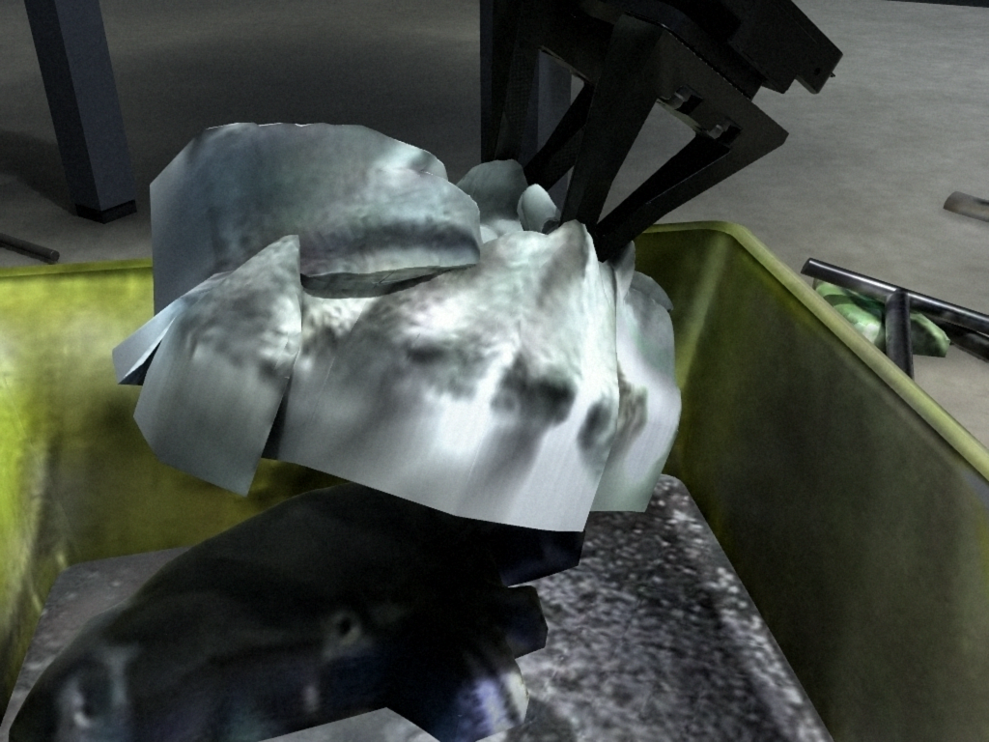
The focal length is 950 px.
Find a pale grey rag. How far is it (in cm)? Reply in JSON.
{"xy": [563, 358], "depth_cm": 28.3}
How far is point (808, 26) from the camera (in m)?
0.277
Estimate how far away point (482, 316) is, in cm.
27.7
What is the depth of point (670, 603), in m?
0.428
